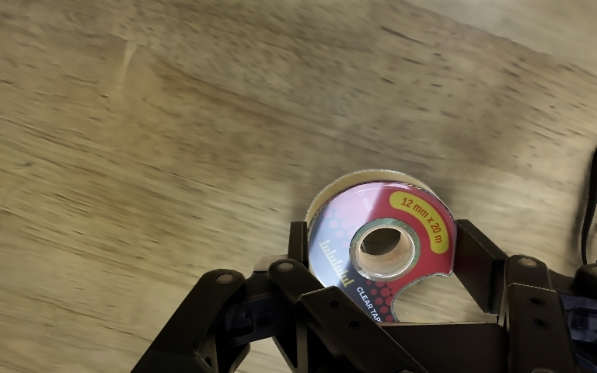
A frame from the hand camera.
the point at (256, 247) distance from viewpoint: 19.1 centimeters.
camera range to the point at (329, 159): 17.6 centimeters.
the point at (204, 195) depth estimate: 18.3 centimeters.
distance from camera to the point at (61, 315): 20.5 centimeters.
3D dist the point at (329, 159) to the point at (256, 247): 5.8 centimeters.
